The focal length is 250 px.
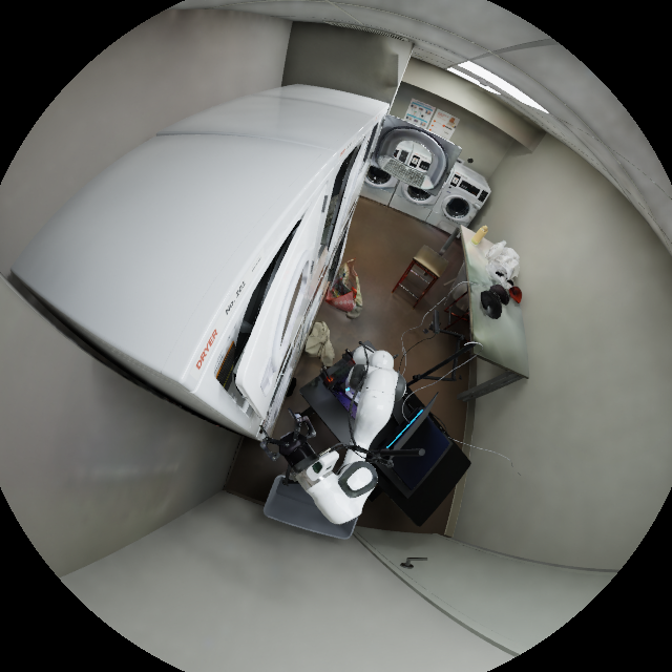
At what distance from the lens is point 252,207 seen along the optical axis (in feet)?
1.312

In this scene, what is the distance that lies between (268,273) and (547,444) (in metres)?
2.183

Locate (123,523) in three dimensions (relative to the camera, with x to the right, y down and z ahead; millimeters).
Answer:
(-570, 502, 371)

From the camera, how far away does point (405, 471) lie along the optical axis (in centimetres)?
127.5

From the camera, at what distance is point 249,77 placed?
2.975 ft

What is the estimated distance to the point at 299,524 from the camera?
1.194 m

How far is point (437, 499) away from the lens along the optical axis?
133.4 centimetres

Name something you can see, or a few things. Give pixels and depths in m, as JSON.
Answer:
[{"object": "dryer door", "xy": [275, 339], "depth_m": 0.546}, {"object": "beige cloth", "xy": [317, 343], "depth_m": 2.357}]

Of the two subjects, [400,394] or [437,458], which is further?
[437,458]

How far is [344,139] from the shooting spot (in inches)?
25.33

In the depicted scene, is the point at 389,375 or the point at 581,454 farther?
the point at 581,454

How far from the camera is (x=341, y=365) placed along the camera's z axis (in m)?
1.628

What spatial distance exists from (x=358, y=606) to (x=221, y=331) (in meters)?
0.973

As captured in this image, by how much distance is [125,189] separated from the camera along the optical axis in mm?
389

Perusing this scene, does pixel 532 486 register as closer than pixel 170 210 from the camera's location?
No

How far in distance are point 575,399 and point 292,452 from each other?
1.946 meters

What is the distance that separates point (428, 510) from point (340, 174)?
2117mm

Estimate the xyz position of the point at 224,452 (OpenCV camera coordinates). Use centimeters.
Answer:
(-72.0, 74.7, 140.9)
